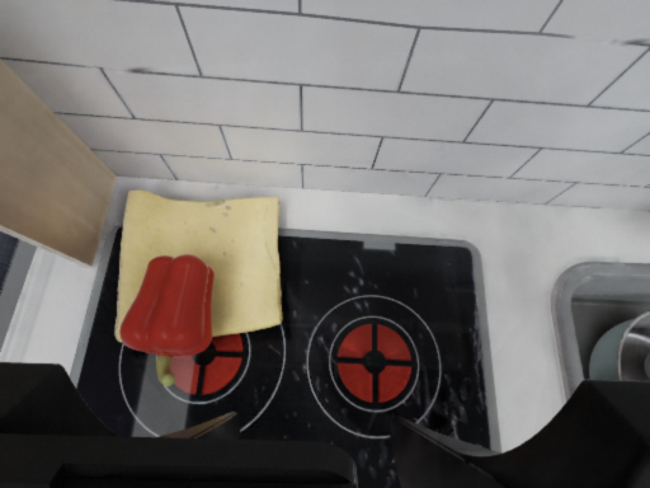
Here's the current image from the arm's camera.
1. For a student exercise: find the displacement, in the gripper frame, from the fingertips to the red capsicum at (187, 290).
left 74 mm; up 24 mm; forward 67 mm
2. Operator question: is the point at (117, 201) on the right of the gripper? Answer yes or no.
no
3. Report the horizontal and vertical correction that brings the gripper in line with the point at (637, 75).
right 149 mm; up 134 mm
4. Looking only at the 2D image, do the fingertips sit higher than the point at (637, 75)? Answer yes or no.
no
